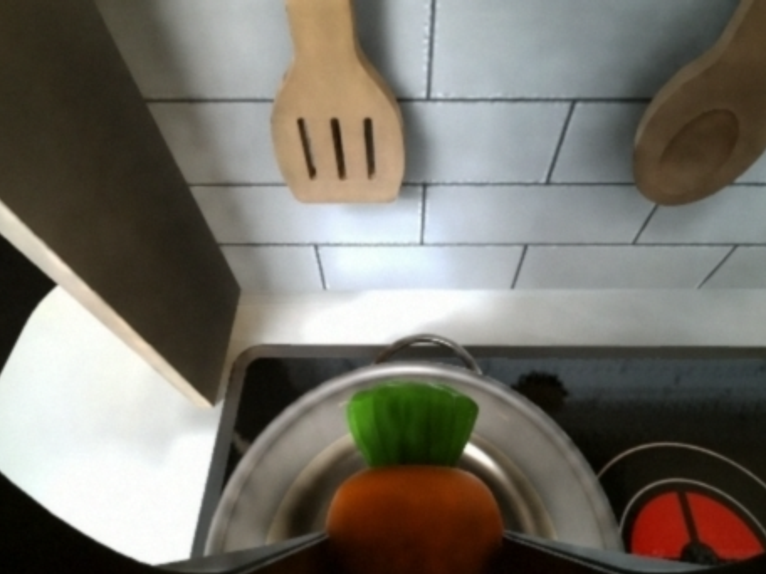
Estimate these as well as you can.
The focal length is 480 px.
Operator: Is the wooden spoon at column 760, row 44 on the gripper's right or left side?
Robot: right
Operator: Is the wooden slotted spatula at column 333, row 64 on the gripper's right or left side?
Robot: left
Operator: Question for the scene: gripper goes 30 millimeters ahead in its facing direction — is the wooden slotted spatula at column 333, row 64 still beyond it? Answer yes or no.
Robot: Yes.
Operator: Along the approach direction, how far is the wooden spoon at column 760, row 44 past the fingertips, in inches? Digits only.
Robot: 2
